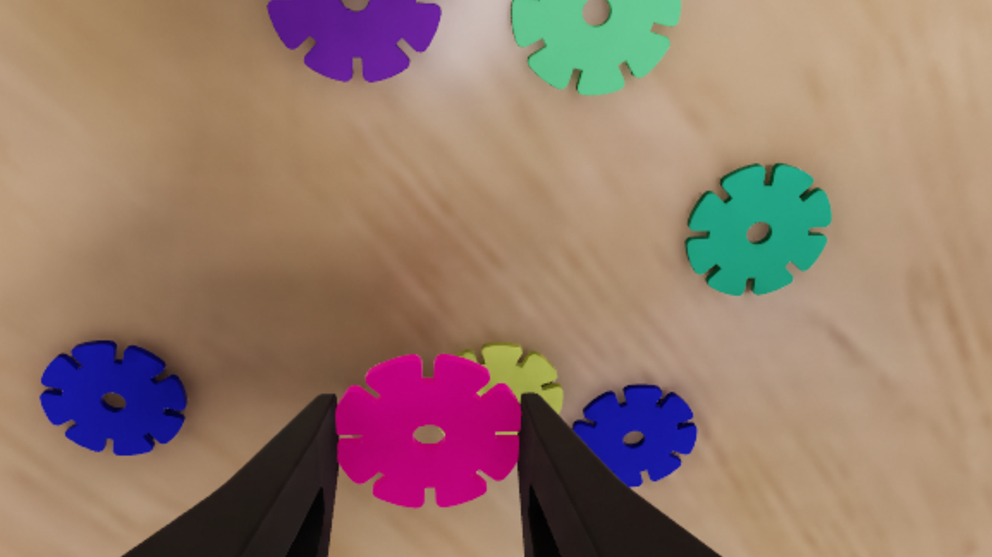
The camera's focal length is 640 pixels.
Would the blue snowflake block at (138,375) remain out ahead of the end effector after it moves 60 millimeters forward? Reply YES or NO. NO.
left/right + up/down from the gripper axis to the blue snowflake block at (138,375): 69 millimeters left, 17 millimeters down.
